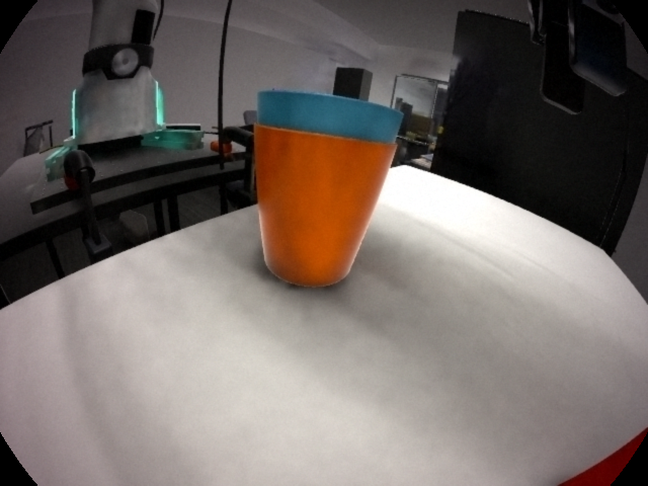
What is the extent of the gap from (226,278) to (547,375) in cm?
20.2

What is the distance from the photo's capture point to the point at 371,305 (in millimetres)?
142

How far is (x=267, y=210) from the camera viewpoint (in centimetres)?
12.6

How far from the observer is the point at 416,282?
0.17 meters

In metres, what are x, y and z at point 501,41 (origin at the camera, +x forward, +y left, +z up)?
(1.012, -1.139, 1.295)

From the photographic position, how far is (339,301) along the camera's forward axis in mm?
142

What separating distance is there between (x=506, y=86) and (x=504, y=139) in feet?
1.17

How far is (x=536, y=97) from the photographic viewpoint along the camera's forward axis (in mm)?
1038

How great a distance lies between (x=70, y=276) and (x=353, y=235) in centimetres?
18.3

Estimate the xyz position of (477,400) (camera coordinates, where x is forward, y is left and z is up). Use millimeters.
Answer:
(89, -70, -72)

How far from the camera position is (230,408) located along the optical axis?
77 mm

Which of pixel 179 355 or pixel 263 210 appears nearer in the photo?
pixel 179 355

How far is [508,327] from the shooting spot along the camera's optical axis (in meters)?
0.13

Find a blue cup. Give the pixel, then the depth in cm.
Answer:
(357, 126), 9.7 cm

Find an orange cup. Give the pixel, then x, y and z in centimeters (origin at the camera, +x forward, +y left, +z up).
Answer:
[318, 178], at (10.7, 0.2, 2.7)

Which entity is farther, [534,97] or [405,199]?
[534,97]

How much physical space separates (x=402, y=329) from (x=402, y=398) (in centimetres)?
4.2

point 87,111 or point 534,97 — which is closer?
point 87,111

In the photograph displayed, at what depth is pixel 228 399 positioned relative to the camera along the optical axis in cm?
8.0
